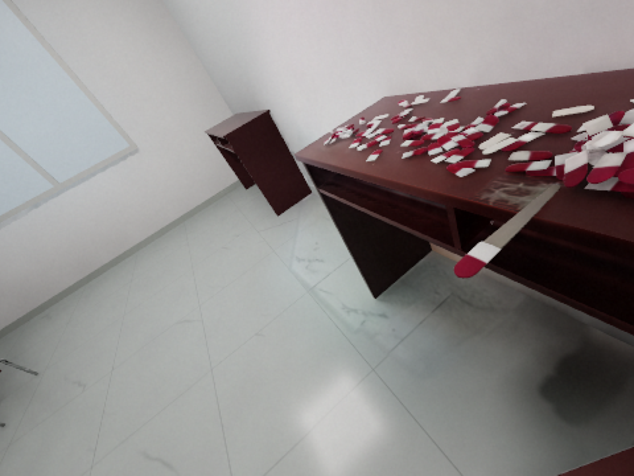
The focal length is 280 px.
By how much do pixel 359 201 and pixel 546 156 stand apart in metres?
0.449

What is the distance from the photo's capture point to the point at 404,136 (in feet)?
1.910

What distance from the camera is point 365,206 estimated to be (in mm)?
721

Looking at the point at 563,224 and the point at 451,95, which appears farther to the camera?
the point at 451,95

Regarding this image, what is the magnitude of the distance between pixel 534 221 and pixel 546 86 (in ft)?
1.316

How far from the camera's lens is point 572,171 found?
0.285m

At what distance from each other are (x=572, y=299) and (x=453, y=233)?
181mm

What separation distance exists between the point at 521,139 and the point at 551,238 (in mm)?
162

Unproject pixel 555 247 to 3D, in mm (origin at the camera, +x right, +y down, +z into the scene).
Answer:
(374, 15, 377)

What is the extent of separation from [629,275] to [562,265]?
0.067 m

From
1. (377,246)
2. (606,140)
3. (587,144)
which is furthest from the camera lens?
(377,246)

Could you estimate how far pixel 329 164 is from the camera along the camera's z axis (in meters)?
0.709

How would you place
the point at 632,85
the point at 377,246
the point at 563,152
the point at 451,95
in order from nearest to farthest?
the point at 563,152, the point at 632,85, the point at 451,95, the point at 377,246

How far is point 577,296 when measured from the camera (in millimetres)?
317

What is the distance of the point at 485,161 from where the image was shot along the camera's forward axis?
395mm

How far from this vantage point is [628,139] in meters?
0.267

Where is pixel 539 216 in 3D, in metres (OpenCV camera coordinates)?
(0.260, -0.025, 0.282)

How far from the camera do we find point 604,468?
38.7 cm

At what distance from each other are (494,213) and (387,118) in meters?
0.537

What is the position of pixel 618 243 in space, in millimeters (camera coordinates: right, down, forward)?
(288, 5, 225)

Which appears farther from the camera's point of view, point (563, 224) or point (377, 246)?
point (377, 246)

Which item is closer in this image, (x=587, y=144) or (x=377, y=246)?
(x=587, y=144)

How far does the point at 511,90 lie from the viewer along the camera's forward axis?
54.6 centimetres
